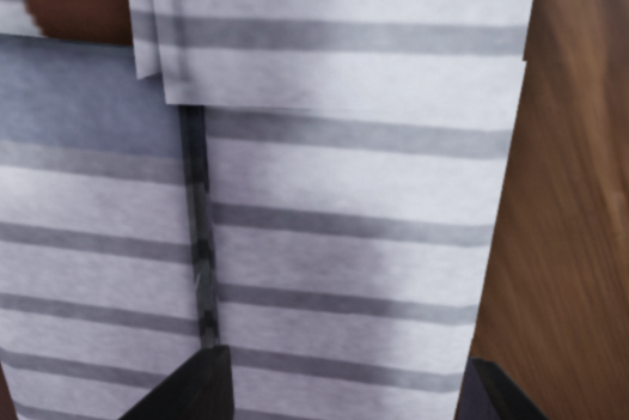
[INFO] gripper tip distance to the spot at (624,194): 10.5 centimetres
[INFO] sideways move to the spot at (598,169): right: 6.4 centimetres
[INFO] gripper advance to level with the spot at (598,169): 7.8 centimetres
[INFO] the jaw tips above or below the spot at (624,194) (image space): below
